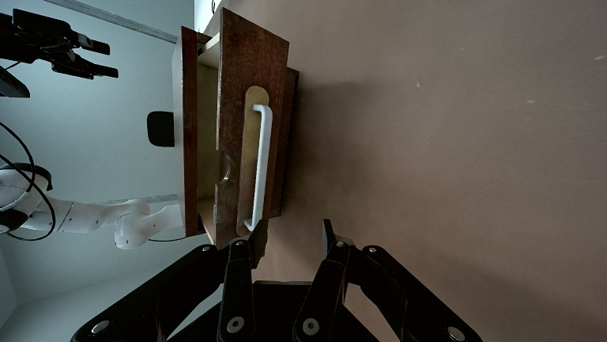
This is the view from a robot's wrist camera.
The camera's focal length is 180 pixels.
The straight-line distance between the gripper tips and the point at (492, 158) is 0.192 metres.
In the plane at right angles to the fingers, the tool must move to align with the brown wooden drawer cabinet near (227, 195) by 0.093 metres to the left and 0.008 metres up.
The tool-frame vertical offset from the gripper line to the point at (291, 80) comes out to 0.202 metres up.
Along the gripper's pointing direction, the brown wooden drawer cabinet near (227, 195) lies ahead of the fingertips by 0.069 metres.
Seen from the wrist camera, the point at (291, 80) is offset from the fingertips by 0.023 metres to the left.
